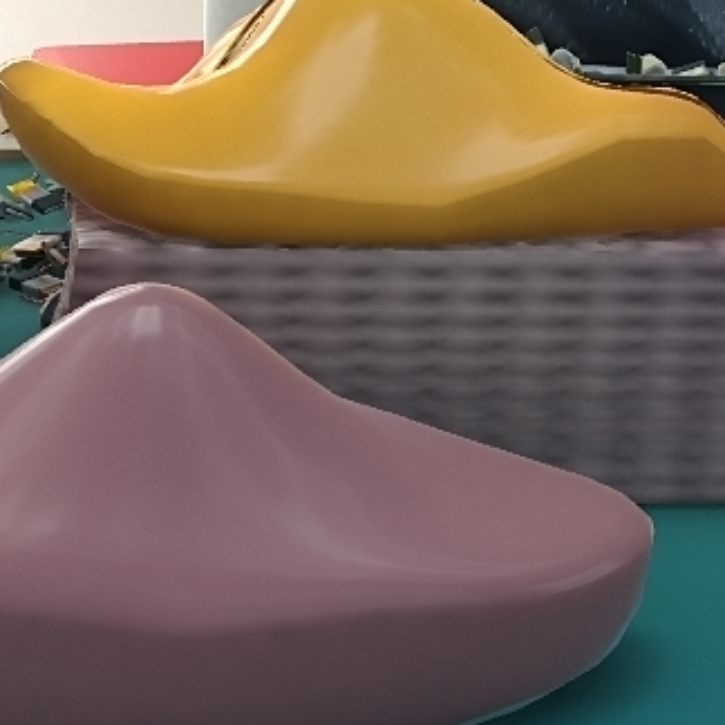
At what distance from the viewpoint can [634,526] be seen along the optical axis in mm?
998

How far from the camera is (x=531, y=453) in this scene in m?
1.159

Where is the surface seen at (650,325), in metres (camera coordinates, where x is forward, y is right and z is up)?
(1.143, 0.127, 0.016)

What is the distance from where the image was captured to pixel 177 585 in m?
0.916

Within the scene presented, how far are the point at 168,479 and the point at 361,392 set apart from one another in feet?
0.740

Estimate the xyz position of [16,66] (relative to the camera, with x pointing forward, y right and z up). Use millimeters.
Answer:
(1175, -157, 135)

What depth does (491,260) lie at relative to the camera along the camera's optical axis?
1.125m

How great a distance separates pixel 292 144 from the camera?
1.117 metres

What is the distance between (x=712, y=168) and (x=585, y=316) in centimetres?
8.6

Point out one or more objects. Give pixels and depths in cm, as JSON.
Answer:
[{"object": "glossy yellow mound", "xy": [314, 159], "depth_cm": 111.4}]

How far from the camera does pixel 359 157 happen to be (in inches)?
44.03

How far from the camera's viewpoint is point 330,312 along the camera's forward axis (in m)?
1.127

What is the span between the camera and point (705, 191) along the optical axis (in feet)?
3.767

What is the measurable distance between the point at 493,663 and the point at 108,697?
0.474 feet

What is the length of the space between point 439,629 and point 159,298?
16.1cm
